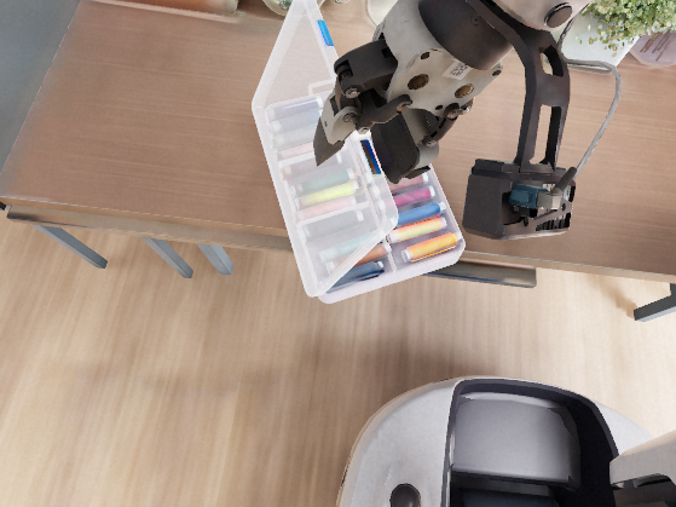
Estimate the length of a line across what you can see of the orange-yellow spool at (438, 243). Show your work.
Actual size ~ 6.5 cm
Opposite edges: (402, 257), (461, 236)
Size in pixels = sqrt((461 - 402)**2 + (257 - 236)**2) = 63 px
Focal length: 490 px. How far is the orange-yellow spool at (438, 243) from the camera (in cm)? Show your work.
Depth = focal length * actual size / size in pixels = 490 * 6.5 / 63 = 50.6 cm
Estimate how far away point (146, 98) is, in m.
0.578
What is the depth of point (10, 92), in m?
0.576
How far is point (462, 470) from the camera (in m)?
0.884
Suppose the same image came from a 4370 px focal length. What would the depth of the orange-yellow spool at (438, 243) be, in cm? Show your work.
Depth = focal length * actual size / size in pixels = 4370 * 6.5 / 63 = 450.9 cm
